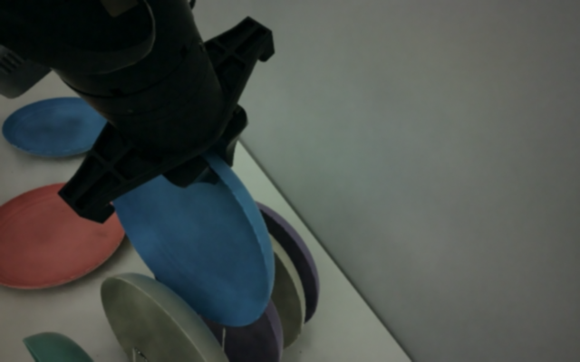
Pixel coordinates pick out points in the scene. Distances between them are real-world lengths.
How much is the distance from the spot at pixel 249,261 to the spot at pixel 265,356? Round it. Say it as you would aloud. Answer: seventeen centimetres
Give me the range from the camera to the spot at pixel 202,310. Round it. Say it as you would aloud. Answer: thirty-three centimetres
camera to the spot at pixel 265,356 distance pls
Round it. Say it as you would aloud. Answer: thirty-nine centimetres
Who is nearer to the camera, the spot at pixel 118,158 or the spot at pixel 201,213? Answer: the spot at pixel 118,158
